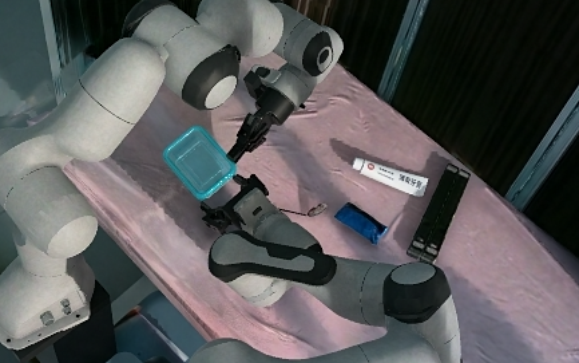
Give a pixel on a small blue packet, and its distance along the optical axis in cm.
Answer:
(373, 229), 169.4 cm

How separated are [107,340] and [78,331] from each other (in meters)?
0.157

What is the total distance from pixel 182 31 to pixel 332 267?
1.518ft

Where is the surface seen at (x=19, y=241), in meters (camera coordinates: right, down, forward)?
(-0.456, 0.102, 1.309)

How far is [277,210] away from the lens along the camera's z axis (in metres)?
1.550

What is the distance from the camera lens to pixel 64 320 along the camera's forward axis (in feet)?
4.865

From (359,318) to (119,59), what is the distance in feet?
1.902

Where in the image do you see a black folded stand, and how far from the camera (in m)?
(417, 249), 1.692 m

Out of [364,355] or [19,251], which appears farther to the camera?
[19,251]

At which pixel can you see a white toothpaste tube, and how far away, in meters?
(400,182), 1.797 meters

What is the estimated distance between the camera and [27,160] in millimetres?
1220

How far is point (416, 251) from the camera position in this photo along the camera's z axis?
1.689 meters

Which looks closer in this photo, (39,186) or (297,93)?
(39,186)

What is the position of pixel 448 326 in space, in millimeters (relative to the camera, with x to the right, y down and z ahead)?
(239, 217, 1174)

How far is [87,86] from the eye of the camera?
1183 mm

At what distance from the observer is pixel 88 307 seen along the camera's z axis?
1504 millimetres

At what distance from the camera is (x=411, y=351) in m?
1.099

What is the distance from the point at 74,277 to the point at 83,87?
0.411 m

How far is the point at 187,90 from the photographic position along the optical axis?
4.044 feet

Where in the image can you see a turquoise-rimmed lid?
[194,164]

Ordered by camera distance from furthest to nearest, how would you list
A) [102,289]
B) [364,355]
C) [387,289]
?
1. [102,289]
2. [387,289]
3. [364,355]
